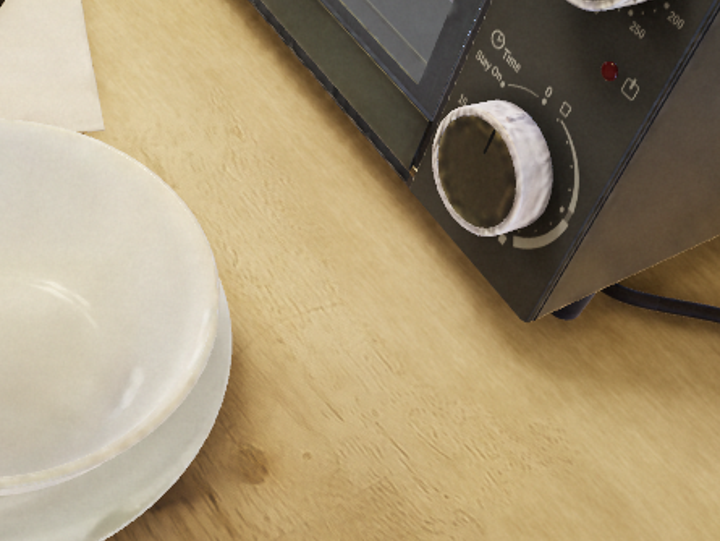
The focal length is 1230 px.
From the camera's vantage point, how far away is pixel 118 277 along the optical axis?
1.339 ft

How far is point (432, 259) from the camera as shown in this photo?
0.460m

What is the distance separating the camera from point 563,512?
401 millimetres

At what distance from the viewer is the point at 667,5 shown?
34.0 centimetres

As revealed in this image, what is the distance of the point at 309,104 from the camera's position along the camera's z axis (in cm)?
50.3

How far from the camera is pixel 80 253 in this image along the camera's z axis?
0.413 meters

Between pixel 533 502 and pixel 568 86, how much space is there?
0.434ft

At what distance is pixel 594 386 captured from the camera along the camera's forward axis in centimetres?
43.6

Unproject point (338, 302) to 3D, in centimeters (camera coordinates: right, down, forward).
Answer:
(-0.8, 1.1, 43.9)

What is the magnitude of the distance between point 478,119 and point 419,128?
5.2 cm

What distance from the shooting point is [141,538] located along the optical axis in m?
0.367

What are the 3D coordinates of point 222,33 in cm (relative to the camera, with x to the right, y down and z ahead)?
(-5.9, -10.2, 52.2)
